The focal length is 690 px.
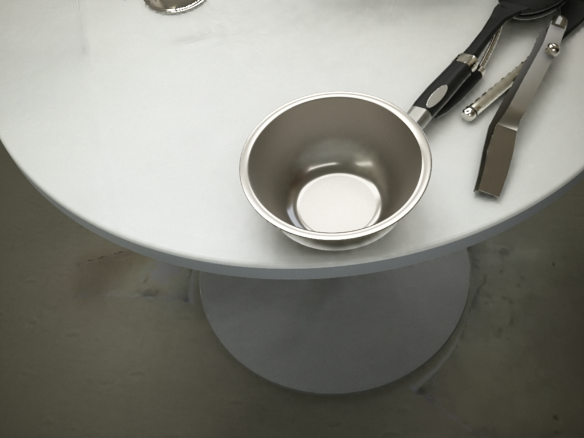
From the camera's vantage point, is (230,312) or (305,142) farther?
(230,312)

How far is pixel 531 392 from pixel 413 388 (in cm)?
23.1

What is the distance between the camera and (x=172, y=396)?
1431 mm

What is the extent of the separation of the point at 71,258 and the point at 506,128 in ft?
3.930

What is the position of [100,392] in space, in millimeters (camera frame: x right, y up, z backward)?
(-400, -363, -1451)

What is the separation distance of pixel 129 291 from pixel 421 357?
0.670 metres

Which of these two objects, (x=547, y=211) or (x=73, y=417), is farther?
(x=547, y=211)

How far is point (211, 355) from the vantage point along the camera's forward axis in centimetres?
147.6

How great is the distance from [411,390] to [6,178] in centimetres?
116.7

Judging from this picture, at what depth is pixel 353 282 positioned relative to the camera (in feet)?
4.983

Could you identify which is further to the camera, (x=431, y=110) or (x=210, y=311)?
(x=210, y=311)

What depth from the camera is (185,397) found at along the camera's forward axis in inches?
56.17

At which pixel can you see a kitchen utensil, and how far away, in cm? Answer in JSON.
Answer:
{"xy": [494, 93], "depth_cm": 78.4}

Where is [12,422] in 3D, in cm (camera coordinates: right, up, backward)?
(-57.7, -42.1, -143.1)

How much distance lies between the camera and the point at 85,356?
150.2 centimetres

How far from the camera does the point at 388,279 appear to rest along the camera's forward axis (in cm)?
151.6

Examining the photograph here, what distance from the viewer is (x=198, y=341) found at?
4.909 ft

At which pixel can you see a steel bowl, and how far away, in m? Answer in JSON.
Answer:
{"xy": [312, 186], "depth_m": 0.748}

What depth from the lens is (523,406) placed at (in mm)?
1351
